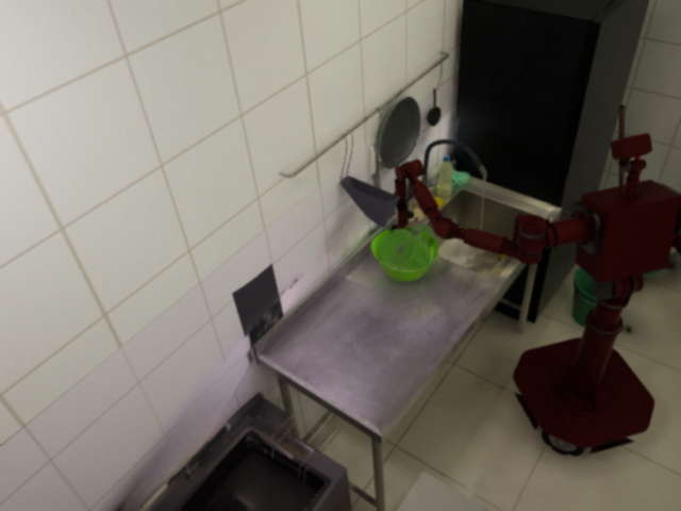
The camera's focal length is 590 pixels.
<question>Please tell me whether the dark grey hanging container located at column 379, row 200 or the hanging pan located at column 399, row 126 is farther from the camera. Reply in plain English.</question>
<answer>Given the dark grey hanging container located at column 379, row 200 and the hanging pan located at column 399, row 126, the farther one from the lens is the hanging pan.</answer>
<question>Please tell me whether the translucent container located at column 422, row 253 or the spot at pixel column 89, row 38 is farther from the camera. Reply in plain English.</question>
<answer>Given the translucent container located at column 422, row 253 and the spot at pixel column 89, row 38, the farther one from the lens is the translucent container located at column 422, row 253.</answer>
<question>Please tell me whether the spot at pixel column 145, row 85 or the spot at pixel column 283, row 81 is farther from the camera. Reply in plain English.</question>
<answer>Given the spot at pixel column 145, row 85 and the spot at pixel column 283, row 81, the farther one from the lens is the spot at pixel column 283, row 81.</answer>
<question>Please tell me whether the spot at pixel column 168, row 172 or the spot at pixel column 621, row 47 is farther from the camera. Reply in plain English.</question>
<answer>Given the spot at pixel column 168, row 172 and the spot at pixel column 621, row 47, the farther one from the lens is the spot at pixel column 621, row 47.</answer>
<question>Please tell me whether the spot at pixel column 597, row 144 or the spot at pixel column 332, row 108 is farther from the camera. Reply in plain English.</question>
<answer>Given the spot at pixel column 597, row 144 and the spot at pixel column 332, row 108, the farther one from the lens is the spot at pixel column 597, row 144.</answer>
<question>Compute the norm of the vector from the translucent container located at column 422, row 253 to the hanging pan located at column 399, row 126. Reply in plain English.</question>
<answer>A straight line from the translucent container located at column 422, row 253 to the hanging pan located at column 399, row 126 would be 0.56 m long.</answer>
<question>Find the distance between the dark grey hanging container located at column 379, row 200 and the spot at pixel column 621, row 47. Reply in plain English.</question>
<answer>distance from the dark grey hanging container located at column 379, row 200 to the spot at pixel column 621, row 47 is roughly 1.37 m</answer>
